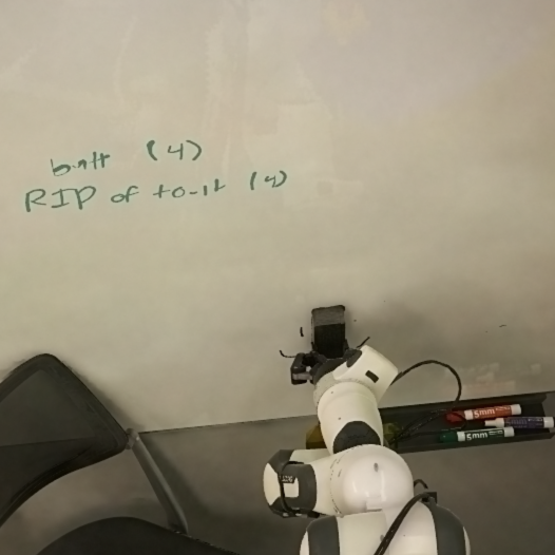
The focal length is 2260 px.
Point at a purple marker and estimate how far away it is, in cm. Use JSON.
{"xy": [502, 422], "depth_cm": 370.7}
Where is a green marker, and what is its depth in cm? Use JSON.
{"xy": [461, 436], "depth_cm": 369.3}
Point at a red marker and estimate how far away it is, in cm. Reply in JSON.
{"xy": [504, 410], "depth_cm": 372.1}
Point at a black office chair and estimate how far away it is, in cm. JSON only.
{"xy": [76, 433], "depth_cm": 362.3}
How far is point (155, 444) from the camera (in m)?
3.748
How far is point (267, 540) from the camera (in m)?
4.023
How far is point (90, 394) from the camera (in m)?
3.563
